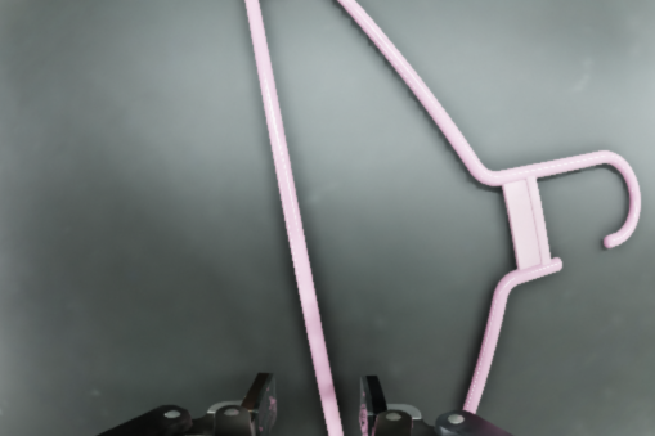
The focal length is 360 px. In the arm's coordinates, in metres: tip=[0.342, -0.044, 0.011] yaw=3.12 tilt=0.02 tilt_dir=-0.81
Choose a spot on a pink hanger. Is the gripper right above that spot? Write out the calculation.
Pink hanger: at (525, 236)
Where the gripper would land: (319, 387)
Gap right in the picture: about 0.100 m
Gap up in the picture: about 0.070 m
Picture right, in the arm's axes = (cos(yaw), sin(yaw)) = (cos(3.12), sin(3.12)) = (-1.000, 0.022)
Picture up, in the arm's axes = (-sin(yaw), cos(yaw)) = (-0.022, -1.000)
Move = gap right * picture right + gap up * picture up = 0.100 * (-1.000, 0.022) + 0.070 * (-0.022, -1.000) = (-0.102, -0.068) m
Goal = tip + move = (0.342, -0.044) + (-0.102, -0.068) = (0.240, -0.112) m
Length of the move = sqrt((-0.102)^2 + (-0.068)^2) = 0.123 m
Lined up (within 0.02 m)? 0.123 >= 0.02, so no
